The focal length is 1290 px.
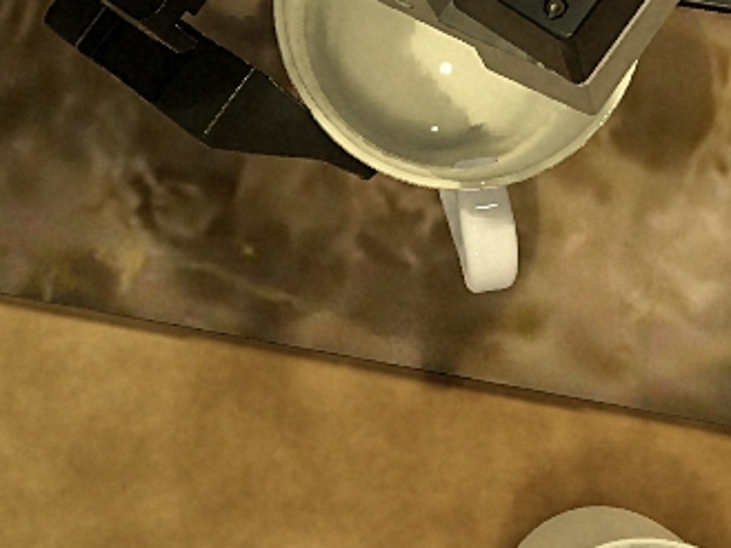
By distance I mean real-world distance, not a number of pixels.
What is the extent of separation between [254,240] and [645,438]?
166mm

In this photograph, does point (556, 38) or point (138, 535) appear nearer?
point (556, 38)

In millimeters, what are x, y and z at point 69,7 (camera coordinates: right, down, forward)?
(-69, -62, 301)

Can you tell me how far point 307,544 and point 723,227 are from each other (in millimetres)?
199

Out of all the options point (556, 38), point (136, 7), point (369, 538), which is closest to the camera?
point (556, 38)

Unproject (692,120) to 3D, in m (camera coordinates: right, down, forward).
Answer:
(0.127, -0.060, 0.495)

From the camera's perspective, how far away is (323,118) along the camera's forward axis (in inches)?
11.65

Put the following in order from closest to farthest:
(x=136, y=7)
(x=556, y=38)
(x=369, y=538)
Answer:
1. (x=556, y=38)
2. (x=136, y=7)
3. (x=369, y=538)

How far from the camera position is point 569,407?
0.491m

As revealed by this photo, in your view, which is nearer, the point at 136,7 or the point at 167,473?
the point at 136,7

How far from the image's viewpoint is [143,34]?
288 mm

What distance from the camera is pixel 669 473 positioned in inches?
19.30

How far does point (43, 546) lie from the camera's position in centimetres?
49.4

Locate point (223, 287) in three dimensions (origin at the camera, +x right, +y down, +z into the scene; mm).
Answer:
(-54, 5, 498)

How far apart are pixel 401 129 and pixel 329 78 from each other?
2.6 cm

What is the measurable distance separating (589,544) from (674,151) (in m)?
0.165

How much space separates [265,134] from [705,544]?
11.29 inches

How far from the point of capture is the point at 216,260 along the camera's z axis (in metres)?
0.498

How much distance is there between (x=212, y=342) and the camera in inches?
19.41

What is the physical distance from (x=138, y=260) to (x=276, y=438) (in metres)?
0.086

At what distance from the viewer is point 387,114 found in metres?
0.386

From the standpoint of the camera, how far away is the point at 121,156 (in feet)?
1.637

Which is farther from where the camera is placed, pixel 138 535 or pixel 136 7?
pixel 138 535
